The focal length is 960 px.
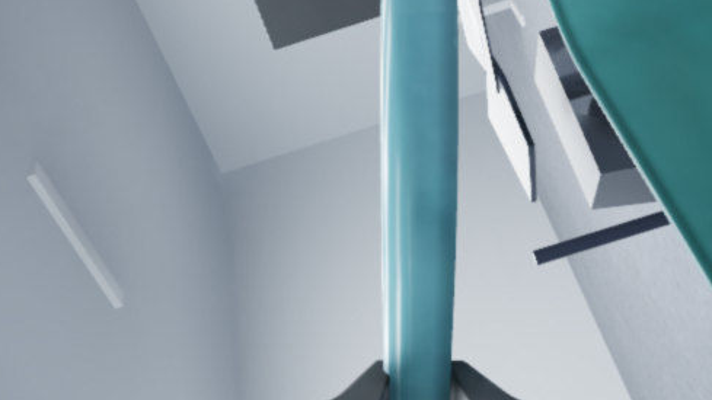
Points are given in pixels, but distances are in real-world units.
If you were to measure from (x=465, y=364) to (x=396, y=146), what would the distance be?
53 mm

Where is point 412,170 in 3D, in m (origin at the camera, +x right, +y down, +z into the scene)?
(0.008, -0.004, 0.141)

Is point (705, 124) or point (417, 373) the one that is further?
point (705, 124)

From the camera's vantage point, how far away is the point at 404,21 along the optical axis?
0.14 m

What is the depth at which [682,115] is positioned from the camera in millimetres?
352

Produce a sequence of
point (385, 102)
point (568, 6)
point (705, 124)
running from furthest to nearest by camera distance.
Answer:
1. point (568, 6)
2. point (705, 124)
3. point (385, 102)

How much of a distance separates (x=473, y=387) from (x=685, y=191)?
19.7 centimetres

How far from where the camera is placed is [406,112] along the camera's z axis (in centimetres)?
14.0

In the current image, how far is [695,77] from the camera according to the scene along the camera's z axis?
1.193 feet

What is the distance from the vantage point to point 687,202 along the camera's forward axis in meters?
0.32

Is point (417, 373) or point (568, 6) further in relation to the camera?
point (568, 6)

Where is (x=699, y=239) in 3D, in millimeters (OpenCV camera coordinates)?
(112, 13, 309)

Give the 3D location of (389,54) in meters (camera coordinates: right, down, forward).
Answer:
(0.005, -0.022, 0.143)

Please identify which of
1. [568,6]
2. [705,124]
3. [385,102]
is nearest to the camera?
[385,102]

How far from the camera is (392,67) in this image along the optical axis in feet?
0.47

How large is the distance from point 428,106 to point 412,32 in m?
0.01

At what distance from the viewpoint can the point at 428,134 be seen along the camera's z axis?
0.460ft

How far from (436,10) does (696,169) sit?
218mm

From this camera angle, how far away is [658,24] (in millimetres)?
394

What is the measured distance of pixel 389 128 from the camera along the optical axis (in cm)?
14.3

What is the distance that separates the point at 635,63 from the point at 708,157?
6.5cm
